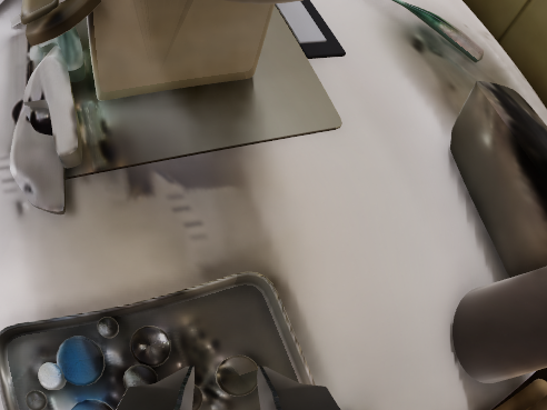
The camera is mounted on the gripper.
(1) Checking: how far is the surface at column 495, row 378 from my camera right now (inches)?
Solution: 7.1
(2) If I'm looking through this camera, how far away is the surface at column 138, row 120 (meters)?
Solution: 0.209
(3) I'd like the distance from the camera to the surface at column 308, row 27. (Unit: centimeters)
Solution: 27.5
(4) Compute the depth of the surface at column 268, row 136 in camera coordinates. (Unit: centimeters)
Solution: 22.5
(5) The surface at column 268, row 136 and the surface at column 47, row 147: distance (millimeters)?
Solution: 120
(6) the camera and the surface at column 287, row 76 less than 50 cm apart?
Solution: yes
